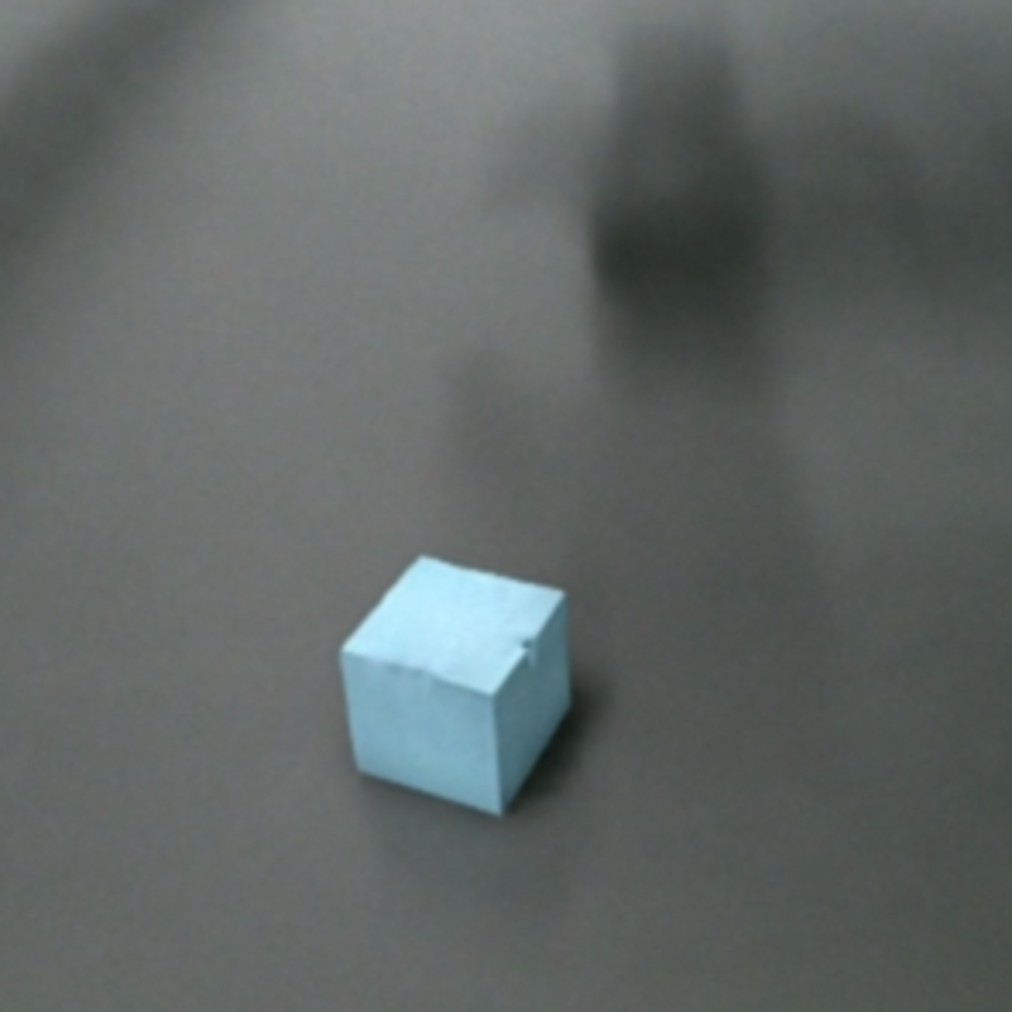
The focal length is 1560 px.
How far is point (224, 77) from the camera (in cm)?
113.3
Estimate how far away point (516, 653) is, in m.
0.53
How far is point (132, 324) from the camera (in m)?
0.86
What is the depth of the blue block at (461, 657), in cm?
55.9
